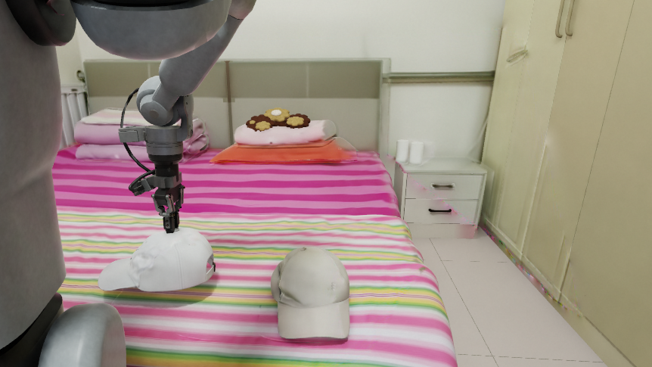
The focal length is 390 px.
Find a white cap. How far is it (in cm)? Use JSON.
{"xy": [168, 255], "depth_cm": 83.0}
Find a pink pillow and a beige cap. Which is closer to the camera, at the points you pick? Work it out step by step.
Pink pillow: pixel (273, 132), depth ≈ 219.2 cm
Beige cap: pixel (312, 275), depth ≈ 82.5 cm
Depths: 82.5 < 219.2
Closer: beige cap
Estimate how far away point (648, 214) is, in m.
1.185
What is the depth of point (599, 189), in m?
1.411
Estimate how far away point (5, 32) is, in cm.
26.2
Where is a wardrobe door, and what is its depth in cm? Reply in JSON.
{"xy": [595, 102], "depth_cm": 144.1}
